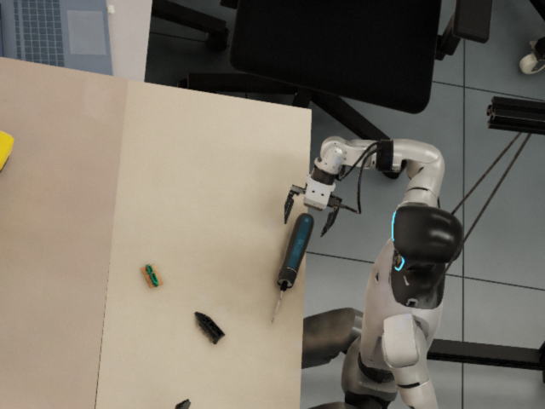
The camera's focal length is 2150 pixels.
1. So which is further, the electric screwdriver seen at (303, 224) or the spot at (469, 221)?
the spot at (469, 221)
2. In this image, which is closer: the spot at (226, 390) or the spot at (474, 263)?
the spot at (226, 390)
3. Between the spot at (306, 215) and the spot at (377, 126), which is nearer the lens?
the spot at (306, 215)
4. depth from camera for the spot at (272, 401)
4.34 metres
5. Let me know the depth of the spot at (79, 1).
4.91 metres
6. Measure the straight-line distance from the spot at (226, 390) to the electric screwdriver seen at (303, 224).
0.41 metres
